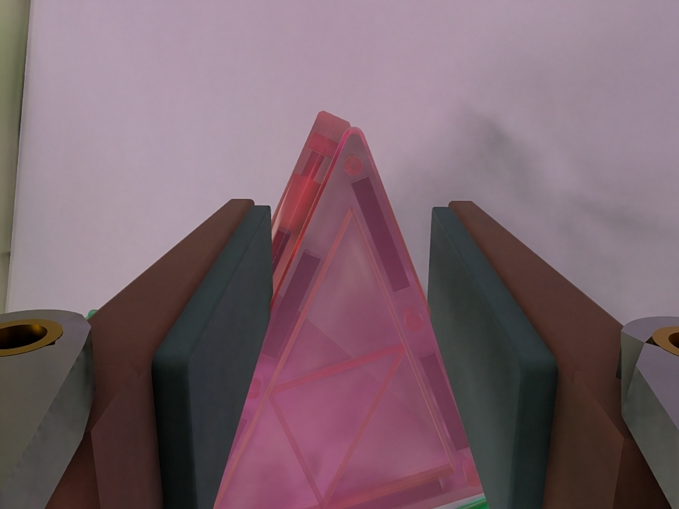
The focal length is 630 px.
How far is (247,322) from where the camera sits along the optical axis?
8.4 centimetres

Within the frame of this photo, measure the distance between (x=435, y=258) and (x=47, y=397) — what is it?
0.076m

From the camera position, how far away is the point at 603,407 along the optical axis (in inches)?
1.69

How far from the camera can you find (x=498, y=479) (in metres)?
0.059

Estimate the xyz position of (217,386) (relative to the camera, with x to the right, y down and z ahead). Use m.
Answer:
(-0.013, 0.014, 0.064)

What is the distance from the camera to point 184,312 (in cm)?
6.2

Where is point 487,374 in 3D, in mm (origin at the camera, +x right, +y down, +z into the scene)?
(15, 12, 64)

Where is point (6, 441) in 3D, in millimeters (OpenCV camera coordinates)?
(-16, 9, 31)

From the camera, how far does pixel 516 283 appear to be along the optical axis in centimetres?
6.8

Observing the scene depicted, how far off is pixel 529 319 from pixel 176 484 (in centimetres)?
3.6

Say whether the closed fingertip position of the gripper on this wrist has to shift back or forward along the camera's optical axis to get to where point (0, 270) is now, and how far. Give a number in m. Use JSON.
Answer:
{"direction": "forward", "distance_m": 0.298}

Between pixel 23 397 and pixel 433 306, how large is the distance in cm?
7.7

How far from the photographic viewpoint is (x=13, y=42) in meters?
0.307

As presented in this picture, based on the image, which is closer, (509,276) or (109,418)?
(109,418)

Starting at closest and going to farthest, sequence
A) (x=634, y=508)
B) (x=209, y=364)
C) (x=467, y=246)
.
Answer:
(x=634, y=508), (x=209, y=364), (x=467, y=246)

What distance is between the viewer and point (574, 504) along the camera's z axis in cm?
4.8

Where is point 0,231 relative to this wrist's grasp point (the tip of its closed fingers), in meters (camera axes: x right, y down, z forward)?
(-0.208, -0.015, 0.273)

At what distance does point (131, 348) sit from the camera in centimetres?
5.2

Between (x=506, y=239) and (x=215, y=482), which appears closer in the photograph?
(x=215, y=482)

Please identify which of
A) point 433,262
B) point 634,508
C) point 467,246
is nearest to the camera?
point 634,508

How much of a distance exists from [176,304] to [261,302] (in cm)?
3.6

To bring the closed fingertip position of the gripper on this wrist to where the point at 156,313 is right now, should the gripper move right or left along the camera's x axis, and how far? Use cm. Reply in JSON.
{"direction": "left", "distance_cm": 1.9}

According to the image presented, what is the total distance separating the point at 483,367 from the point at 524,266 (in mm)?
14

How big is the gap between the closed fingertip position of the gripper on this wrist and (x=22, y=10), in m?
0.271

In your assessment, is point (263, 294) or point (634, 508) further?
point (263, 294)

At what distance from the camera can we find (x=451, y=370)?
0.086 meters

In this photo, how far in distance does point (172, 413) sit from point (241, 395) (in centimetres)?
2.7
